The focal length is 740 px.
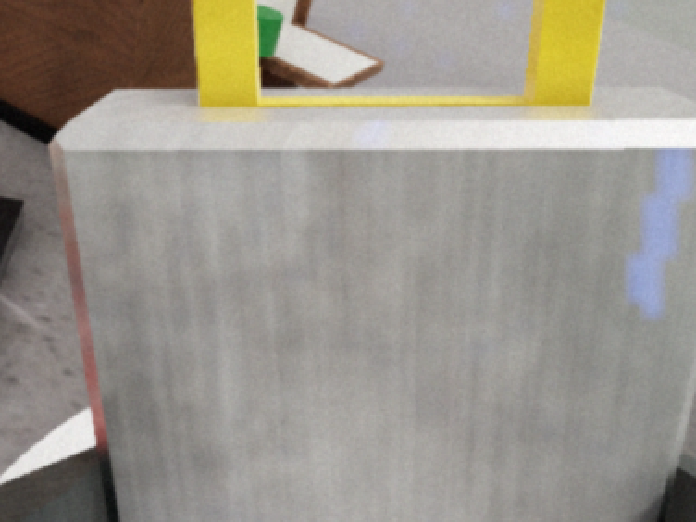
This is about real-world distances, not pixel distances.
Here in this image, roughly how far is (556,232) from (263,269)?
21 millimetres

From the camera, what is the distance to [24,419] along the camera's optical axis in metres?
0.205

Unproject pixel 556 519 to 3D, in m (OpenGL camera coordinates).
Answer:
(0.018, -0.022, -0.064)

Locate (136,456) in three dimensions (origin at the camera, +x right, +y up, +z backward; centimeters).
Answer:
(-1.8, -1.6, -6.1)

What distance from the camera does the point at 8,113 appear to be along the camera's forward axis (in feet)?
1.067

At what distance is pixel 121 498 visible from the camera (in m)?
0.062

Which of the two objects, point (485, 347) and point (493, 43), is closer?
point (485, 347)

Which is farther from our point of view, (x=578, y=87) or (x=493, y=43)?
(x=493, y=43)

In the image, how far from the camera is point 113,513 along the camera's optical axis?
0.064 metres

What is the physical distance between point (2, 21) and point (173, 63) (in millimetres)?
73

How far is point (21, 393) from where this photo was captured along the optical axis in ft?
0.694

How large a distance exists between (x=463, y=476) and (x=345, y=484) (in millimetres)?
10

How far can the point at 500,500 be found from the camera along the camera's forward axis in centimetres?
6.3

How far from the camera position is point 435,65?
58.0 centimetres

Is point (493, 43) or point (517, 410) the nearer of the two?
point (517, 410)

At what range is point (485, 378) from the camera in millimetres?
59

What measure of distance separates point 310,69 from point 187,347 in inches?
12.61

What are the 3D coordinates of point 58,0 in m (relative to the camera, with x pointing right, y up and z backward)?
(-0.116, 0.104, -0.292)

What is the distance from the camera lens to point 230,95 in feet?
0.183
